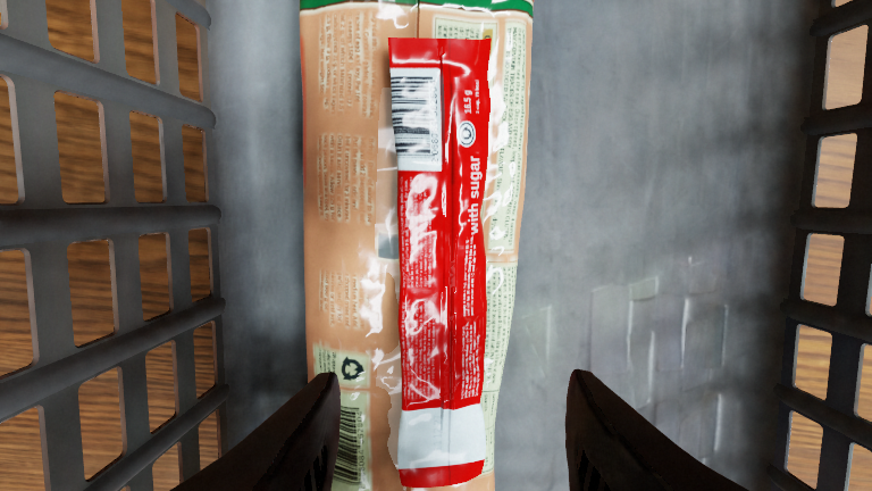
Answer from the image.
How would the gripper need to translate, in its own coordinates, for its tips to touch the point at x=545, y=468?
=> Roughly 1.9 in to the right, 4.1 in down and 2.4 in forward.
Does pointing the jaws straight at the red stick packet at x=447, y=188 require an upward or a downward shift in the gripper camera image?
=> It has to go up to point at the red stick packet at x=447, y=188.
How should the TCP move, along its own three axes, to reach the point at x=433, y=84?
=> Move the gripper 0.1 in to the left, 2.4 in up and 2.7 in forward.
Are my fingertips within 6 in of the point at x=495, y=43?
=> Yes.
How far in front of the end effector tip, along its axis, is the red stick packet at x=447, y=188?
=> Approx. 2.3 in.
